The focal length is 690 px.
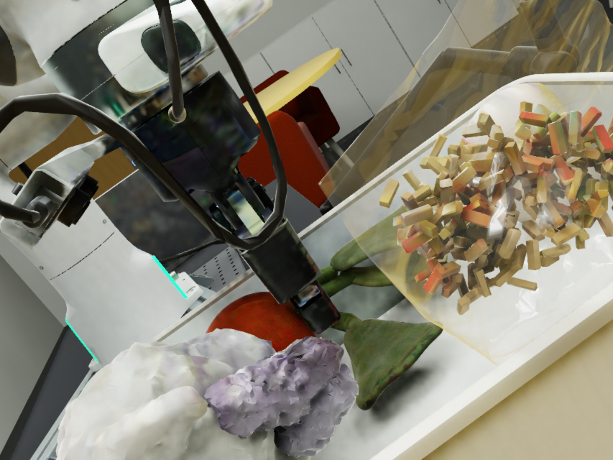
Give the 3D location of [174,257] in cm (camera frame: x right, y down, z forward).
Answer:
(-20.8, 4.4, 109.4)

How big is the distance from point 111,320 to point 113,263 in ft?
0.244

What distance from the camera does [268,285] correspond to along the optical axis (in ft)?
1.312

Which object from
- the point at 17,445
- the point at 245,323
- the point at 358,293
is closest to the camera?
the point at 245,323

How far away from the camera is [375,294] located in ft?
1.666

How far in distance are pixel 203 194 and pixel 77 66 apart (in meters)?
1.047

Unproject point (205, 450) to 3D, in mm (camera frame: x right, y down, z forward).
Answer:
(-44, 97, 305)

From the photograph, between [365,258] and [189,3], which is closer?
[189,3]

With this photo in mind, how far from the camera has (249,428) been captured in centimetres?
31.1

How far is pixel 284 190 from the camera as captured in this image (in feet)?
1.044

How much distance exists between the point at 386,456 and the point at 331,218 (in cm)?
28.7

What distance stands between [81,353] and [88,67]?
3.467ft

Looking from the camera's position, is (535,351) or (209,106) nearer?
(535,351)

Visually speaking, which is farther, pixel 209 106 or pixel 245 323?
pixel 245 323

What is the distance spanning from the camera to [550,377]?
0.233m

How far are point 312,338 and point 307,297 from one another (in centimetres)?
10.0

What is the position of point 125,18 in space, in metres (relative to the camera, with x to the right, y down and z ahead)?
(-0.094, -0.110, 0.359)

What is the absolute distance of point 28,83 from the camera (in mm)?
834

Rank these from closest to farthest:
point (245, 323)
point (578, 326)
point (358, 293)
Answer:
point (578, 326)
point (245, 323)
point (358, 293)

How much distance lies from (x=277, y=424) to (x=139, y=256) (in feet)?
2.074

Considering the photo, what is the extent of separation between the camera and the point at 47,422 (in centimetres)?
107.9

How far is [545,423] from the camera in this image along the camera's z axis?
239 millimetres

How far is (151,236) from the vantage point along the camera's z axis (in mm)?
1407
